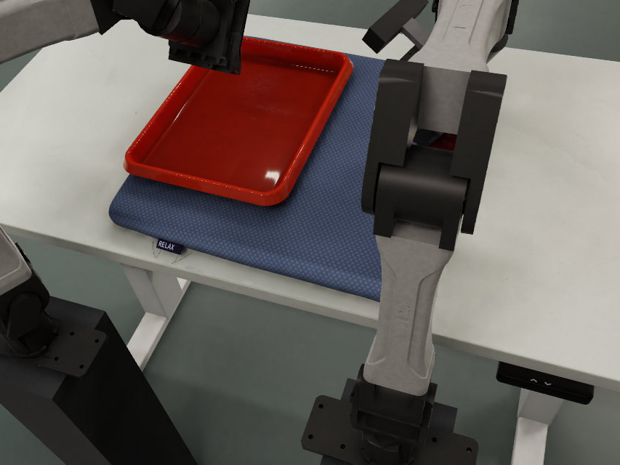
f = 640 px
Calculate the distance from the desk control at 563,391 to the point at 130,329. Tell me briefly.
Just about 47.6 inches.
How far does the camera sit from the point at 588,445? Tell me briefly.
Approximately 55.7 inches.
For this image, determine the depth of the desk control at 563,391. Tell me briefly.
That's 29.7 inches.
